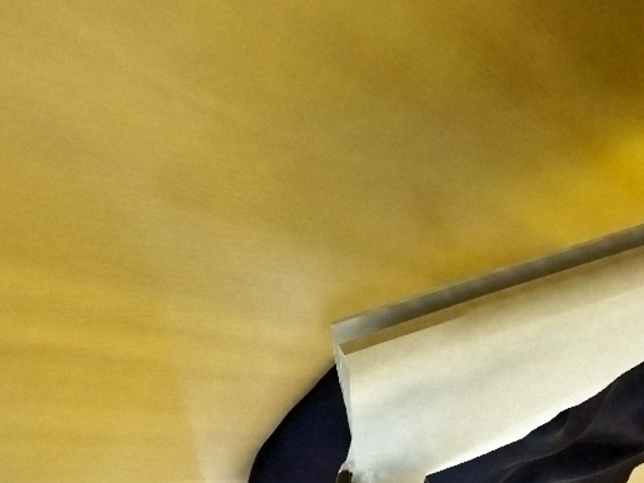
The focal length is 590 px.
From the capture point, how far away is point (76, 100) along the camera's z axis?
0.456 ft

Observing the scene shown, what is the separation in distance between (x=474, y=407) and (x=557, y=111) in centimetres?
14.6

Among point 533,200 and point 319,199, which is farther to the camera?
point 533,200

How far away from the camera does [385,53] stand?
157 millimetres

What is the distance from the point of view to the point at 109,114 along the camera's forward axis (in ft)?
0.472

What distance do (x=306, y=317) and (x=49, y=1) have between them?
14.6 cm

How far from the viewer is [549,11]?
0.165m

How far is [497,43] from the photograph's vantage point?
16.7 cm

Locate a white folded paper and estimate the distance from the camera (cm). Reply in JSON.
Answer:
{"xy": [564, 307], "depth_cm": 6.4}

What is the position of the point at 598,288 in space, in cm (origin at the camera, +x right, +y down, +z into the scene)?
(3.0, 0.5, 6.4)

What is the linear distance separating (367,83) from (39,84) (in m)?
0.079

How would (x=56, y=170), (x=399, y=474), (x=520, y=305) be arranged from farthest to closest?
(x=56, y=170) → (x=399, y=474) → (x=520, y=305)

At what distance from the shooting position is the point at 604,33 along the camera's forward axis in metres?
0.177

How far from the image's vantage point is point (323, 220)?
0.197 m

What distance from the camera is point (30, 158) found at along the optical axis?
0.478 feet

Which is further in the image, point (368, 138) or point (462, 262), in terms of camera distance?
point (462, 262)

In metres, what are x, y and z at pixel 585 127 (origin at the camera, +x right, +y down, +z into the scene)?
(0.092, -0.039, 0.206)

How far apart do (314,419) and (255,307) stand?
83mm
